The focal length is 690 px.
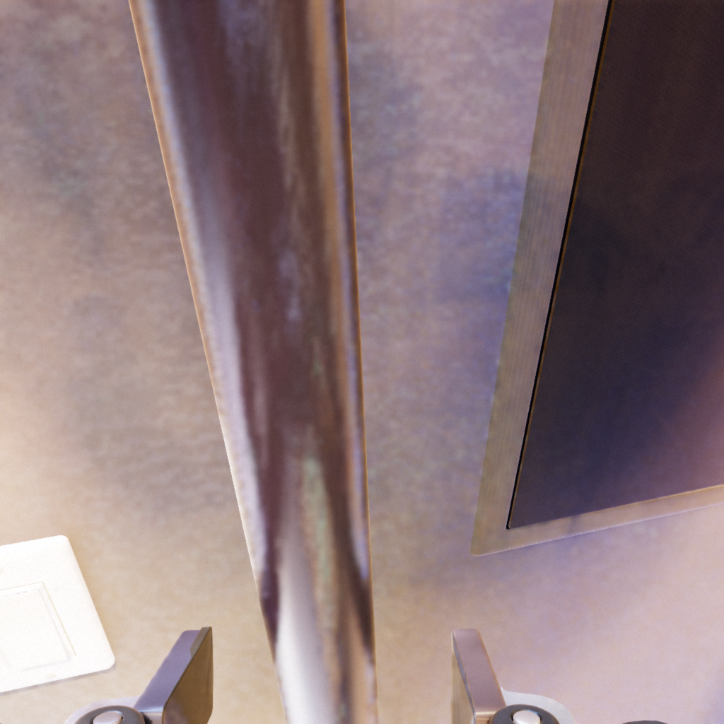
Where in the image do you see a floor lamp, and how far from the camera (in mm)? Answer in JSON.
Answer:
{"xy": [236, 97], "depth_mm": 68}

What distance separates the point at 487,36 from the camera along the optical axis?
24.6 centimetres

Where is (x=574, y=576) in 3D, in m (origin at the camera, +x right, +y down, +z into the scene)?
(0.145, 0.147, 0.474)

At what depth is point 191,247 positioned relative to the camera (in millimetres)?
81

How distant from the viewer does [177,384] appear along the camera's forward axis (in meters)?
0.30

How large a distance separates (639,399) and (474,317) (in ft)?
0.40

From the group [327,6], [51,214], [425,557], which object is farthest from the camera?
[425,557]

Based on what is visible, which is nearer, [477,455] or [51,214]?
[51,214]

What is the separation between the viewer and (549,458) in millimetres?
390

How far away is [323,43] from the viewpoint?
0.07 metres

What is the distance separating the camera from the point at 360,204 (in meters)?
0.27

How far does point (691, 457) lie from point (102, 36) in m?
0.38

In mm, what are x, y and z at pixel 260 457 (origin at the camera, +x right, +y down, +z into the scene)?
(-14, 14, 99)

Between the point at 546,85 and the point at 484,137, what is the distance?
1.14 inches

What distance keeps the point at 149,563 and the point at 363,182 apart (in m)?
0.23

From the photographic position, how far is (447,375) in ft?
1.10

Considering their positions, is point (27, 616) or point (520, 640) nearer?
point (27, 616)

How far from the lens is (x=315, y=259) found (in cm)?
8.0
